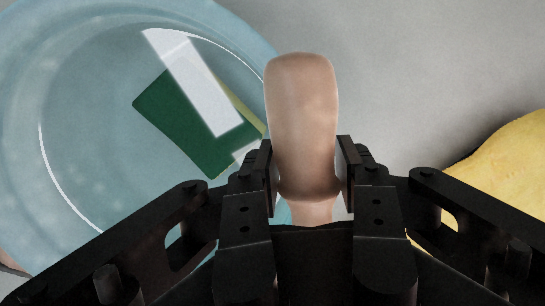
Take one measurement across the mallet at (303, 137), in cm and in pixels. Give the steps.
Physical size ≈ 2.7 cm
Edges: (271, 141), (335, 135)
Size in pixels = √((335 - 271)² + (141 - 135)²) = 64 px
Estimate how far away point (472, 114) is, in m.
0.306
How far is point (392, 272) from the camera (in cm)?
5.9
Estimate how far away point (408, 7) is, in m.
0.278
